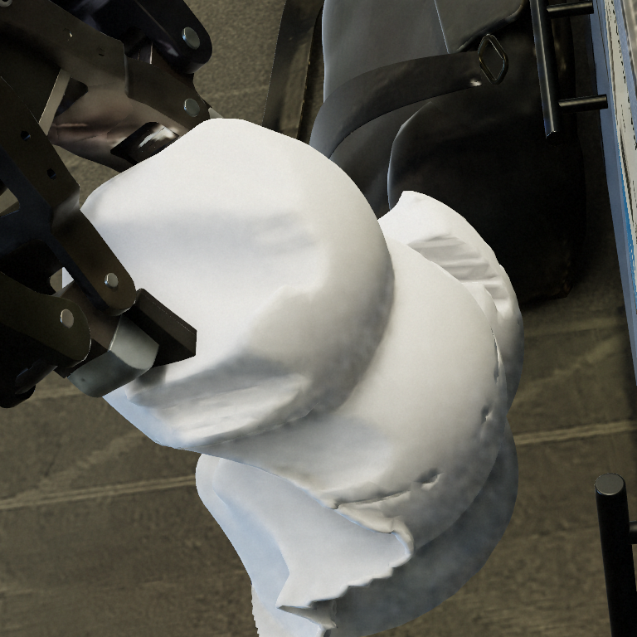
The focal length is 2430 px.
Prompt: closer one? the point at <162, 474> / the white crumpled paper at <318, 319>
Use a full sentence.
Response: Of the point at <162, 474> and the white crumpled paper at <318, 319>, nearest the camera position is the white crumpled paper at <318, 319>.

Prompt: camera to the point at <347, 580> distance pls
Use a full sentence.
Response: The distance from the camera to the point at <347, 580> is 0.574 m.

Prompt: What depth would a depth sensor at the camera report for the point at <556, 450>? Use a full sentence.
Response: The z-distance from the camera to the point at <556, 450> is 1.738 m.

